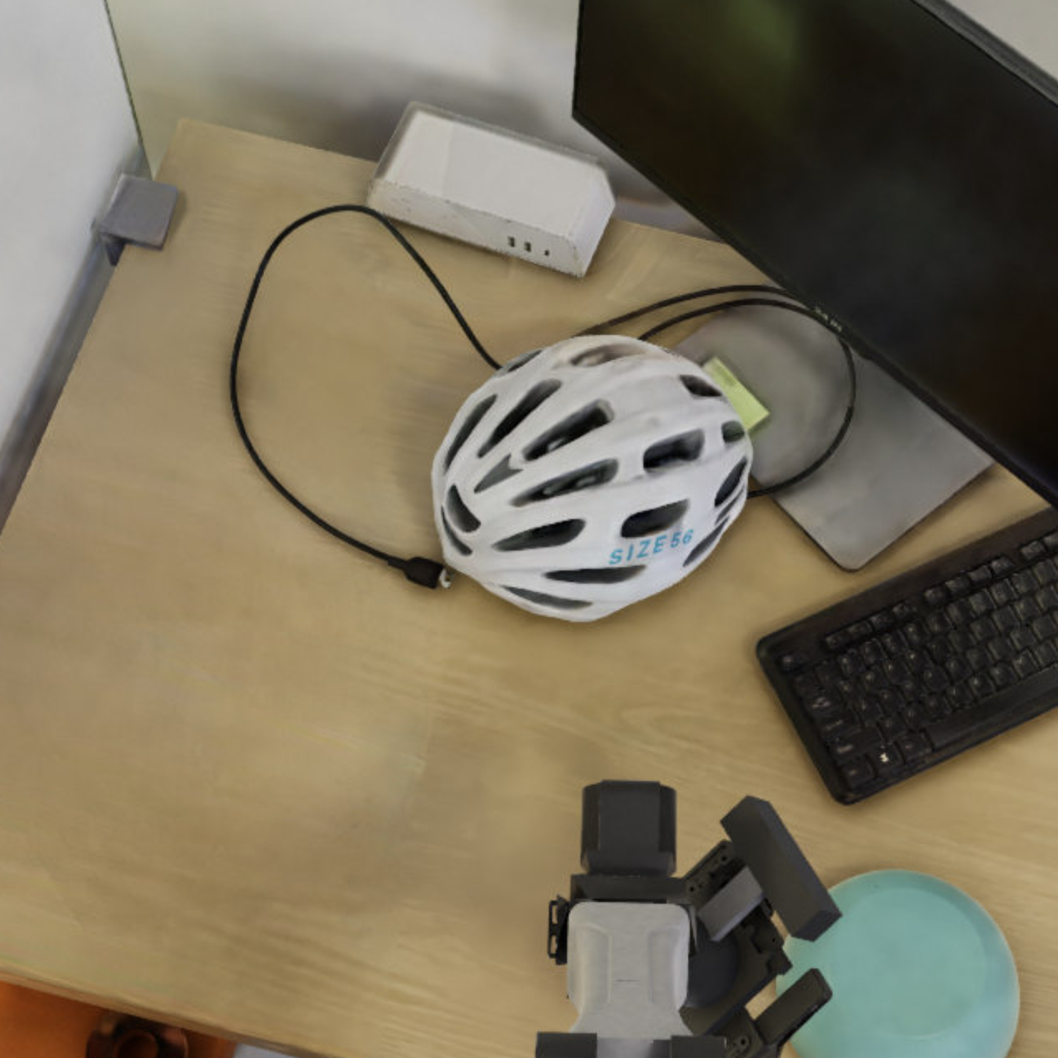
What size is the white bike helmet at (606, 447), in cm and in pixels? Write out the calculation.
Actual span ≈ 22.3 cm
Edges: (522, 608), (659, 346)
Span in the image = √((659 - 522)² + (608 - 346)²) = 296 px
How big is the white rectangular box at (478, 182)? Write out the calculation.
Actual span ≈ 18.9 cm
Edges: (383, 152), (606, 223)
Span in the image = √((606 - 383)² + (223 - 152)²) = 234 px
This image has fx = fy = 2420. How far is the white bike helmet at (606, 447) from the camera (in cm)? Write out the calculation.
Distance from the camera = focal length · actual span / span in the image = 2420 · 22.3 / 296 = 182.3 cm
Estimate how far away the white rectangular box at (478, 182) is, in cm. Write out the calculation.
Distance from the camera = focal length · actual span / span in the image = 2420 · 18.9 / 234 = 195.5 cm
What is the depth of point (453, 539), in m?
1.816
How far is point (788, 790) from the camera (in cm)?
177.2
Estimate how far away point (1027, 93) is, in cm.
144.5
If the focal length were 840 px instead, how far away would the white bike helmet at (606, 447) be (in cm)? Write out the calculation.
Distance from the camera = focal length · actual span / span in the image = 840 · 22.3 / 296 = 63.3 cm
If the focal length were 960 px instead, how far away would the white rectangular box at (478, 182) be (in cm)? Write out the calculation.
Distance from the camera = focal length · actual span / span in the image = 960 · 18.9 / 234 = 77.5 cm
